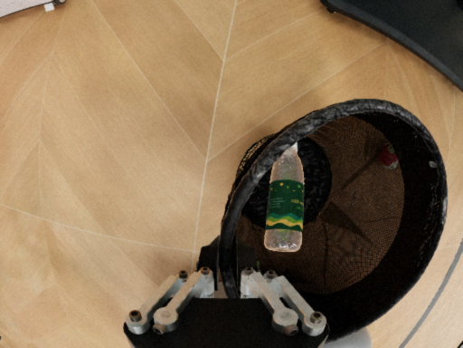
Laterally, the clear plastic bottle located at column 286, row 224 lies away from the gripper tips by 7.7 cm right.
The picture puts the clear plastic bottle located at column 286, row 224 at a depth of 29.0 cm.
